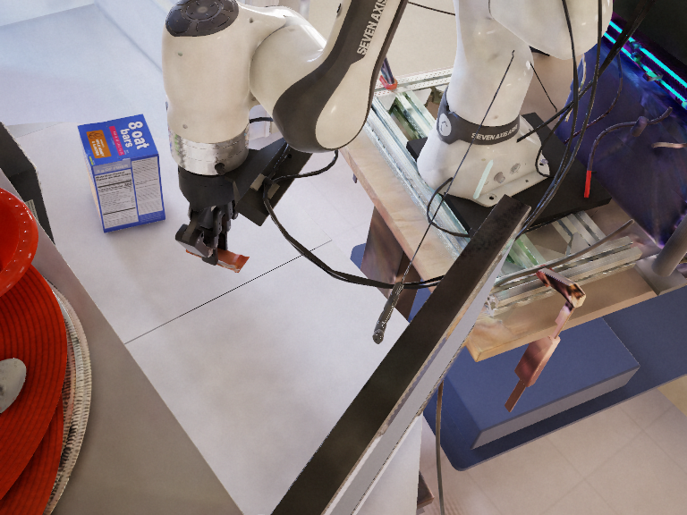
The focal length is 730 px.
Q: How much distance separates the camera from the orange sachet at (225, 257) (m)? No need to be exact. Just the number.
A: 0.96
Q: From the camera's point of view, is the surface at (564, 80) more than 3.2 m away?
A: No.
Q: What distance is there between the whitish woven place mat at (61, 485) and the blue snack box at (114, 175) (m)? No need to be exact. Just the number.
A: 0.56
Q: Which is nearer to the camera, would you say: the blue snack box at (114, 175) or the whitish woven place mat at (61, 485)?
A: whitish woven place mat
